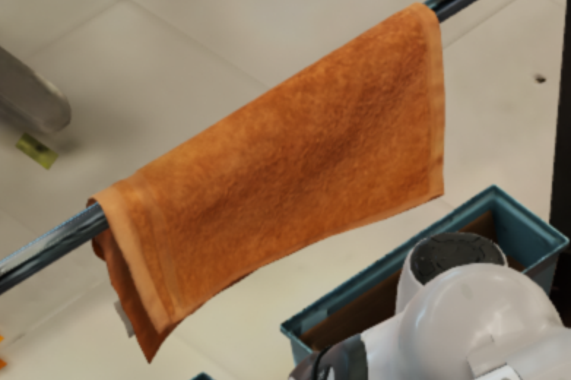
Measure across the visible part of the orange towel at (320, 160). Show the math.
Real span ≈ 30.6 cm
Edges: (111, 280), (445, 89)
Span in pixels = √((445 - 111)² + (280 - 89)²) = 385 px
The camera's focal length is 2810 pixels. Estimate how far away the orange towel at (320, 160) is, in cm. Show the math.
Distance = focal length × real span / span in pixels = 2810 × 30.6 / 385 = 223.3 cm
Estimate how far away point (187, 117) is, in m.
3.757
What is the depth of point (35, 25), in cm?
389.8
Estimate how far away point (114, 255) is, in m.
2.134
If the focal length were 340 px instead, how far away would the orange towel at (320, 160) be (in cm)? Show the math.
Distance = focal length × real span / span in pixels = 340 × 30.6 / 385 = 27.0 cm
